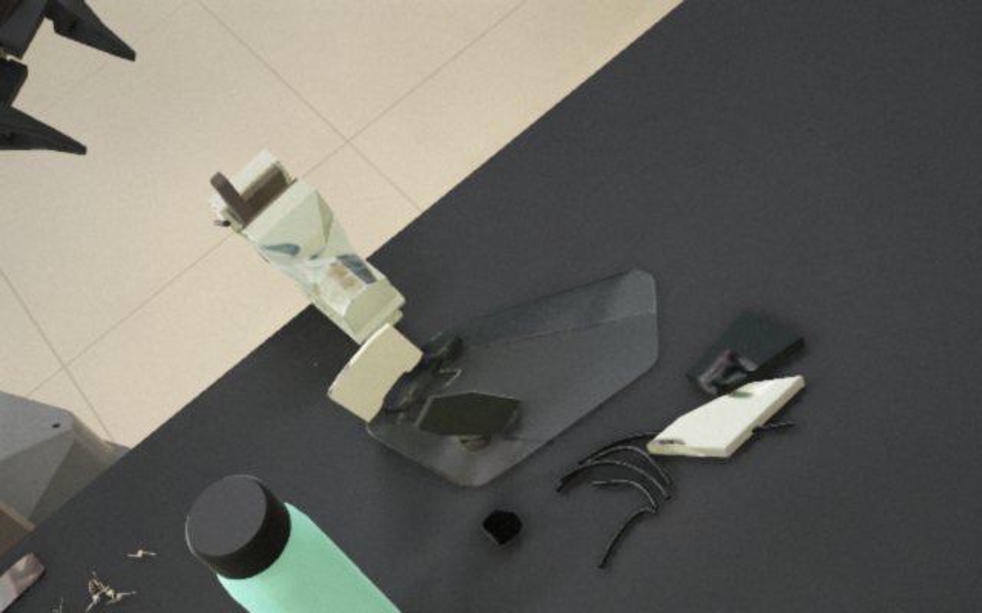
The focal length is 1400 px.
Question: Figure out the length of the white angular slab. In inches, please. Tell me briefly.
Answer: It measures roughly 3.9 inches.

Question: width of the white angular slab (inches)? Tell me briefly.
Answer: I'd say 1.4 inches.

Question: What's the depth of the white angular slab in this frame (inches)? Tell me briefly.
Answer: I'd say 36.4 inches.

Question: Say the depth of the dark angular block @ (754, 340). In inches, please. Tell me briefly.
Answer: About 37.5 inches from the camera.

